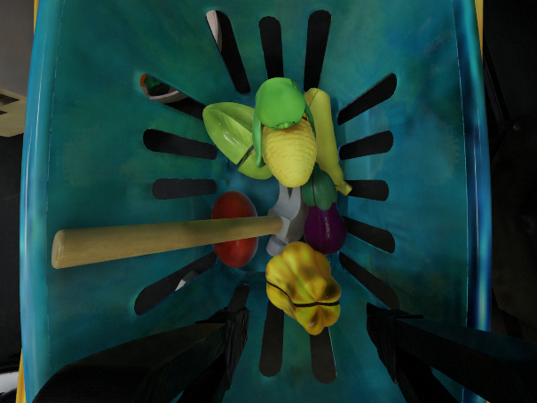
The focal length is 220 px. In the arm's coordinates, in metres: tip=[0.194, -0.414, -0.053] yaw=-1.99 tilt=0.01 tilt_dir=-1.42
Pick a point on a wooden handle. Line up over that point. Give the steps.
Wooden handle: at (281, 230)
Spot straight below the gripper: (304, 298)
Gap right in the picture ≈ -0.016 m
Gap up in the picture ≈ 0.029 m
Picture right, in the arm's axes = (cos(yaw), sin(yaw)) = (cos(-1.99), sin(-1.99)) = (-0.407, -0.913)
Picture up, in the arm's axes = (-sin(yaw), cos(yaw)) = (0.913, -0.407)
Move = gap right × picture right + gap up × picture up = -0.016 × (-0.407, -0.913) + 0.029 × (0.913, -0.407) = (0.033, 0.003) m
Goal = tip + move = (0.194, -0.414) + (0.033, 0.003) = (0.227, -0.411) m
Distance to move = √(0.033² + 0.003²) = 0.033 m
Lined up before moving (within 0.02 m)? 0.033 ≥ 0.02, so no
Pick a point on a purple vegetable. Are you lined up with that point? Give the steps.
Purple vegetable: at (332, 226)
Spot straight below the gripper: (304, 298)
Gap right in the picture ≈ 0.023 m
Gap up in the picture ≈ 0.034 m
Picture right, in the arm's axes = (cos(yaw), sin(yaw)) = (cos(-1.99), sin(-1.99)) = (-0.407, -0.913)
Picture up, in the arm's axes = (-sin(yaw), cos(yaw)) = (0.913, -0.407)
Move = gap right × picture right + gap up × picture up = 0.023 × (-0.407, -0.913) + 0.034 × (0.913, -0.407) = (0.022, -0.035) m
Goal = tip + move = (0.194, -0.414) + (0.022, -0.035) = (0.216, -0.449) m
Distance to move = √(0.022² + (-0.035)²) = 0.041 m
Lined up (within 0.02 m)? 0.041 ≥ 0.02, so no
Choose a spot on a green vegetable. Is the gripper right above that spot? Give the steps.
Green vegetable: at (233, 139)
Spot straight below the gripper: (304, 298)
Gap right in the picture ≈ -0.055 m
Gap up in the picture ≈ 0.103 m
Picture right, in the arm's axes = (cos(yaw), sin(yaw)) = (cos(-1.99), sin(-1.99)) = (-0.407, -0.913)
Picture up, in the arm's axes = (-sin(yaw), cos(yaw)) = (0.913, -0.407)
Move = gap right × picture right + gap up × picture up = -0.055 × (-0.407, -0.913) + 0.103 × (0.913, -0.407) = (0.116, 0.008) m
Goal = tip + move = (0.194, -0.414) + (0.116, 0.008) = (0.310, -0.406) m
Distance to move = √(0.116² + 0.008²) = 0.116 m
Lined up (within 0.02 m)? 0.116 ≥ 0.02, so no
